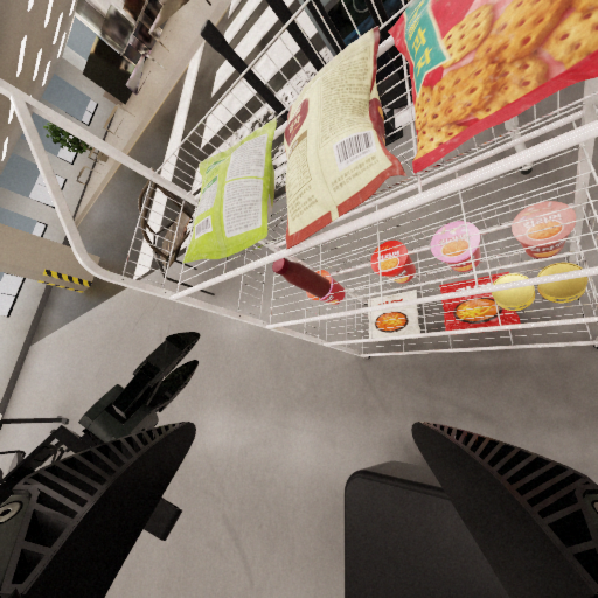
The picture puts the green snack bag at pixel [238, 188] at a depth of 14.9 in.
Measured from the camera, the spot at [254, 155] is 15.5 in away.
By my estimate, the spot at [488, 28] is 7.8 in from the camera.
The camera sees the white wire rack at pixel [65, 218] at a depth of 17.7 in.
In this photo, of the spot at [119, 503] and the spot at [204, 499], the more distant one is the spot at [204, 499].
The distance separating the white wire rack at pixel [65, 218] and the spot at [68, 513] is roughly 21.1 in.
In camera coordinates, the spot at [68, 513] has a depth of 2.7 in.
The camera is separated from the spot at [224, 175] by 15.8 in.
